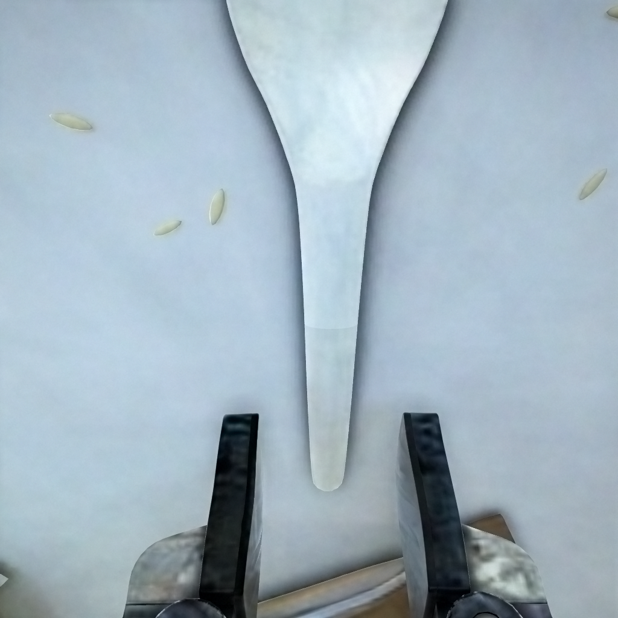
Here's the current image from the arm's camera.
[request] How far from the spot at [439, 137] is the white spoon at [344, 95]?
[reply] Approximately 20 mm.
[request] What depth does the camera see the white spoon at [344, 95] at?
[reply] Approximately 112 mm.
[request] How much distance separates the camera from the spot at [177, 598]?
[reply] Approximately 99 mm.
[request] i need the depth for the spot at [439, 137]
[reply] Approximately 119 mm.
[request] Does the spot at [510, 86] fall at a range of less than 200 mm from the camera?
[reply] Yes.
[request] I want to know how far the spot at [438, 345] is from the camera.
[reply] Approximately 146 mm.
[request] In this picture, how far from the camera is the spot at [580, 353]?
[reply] Approximately 147 mm.
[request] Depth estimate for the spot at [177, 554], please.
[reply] Approximately 105 mm.
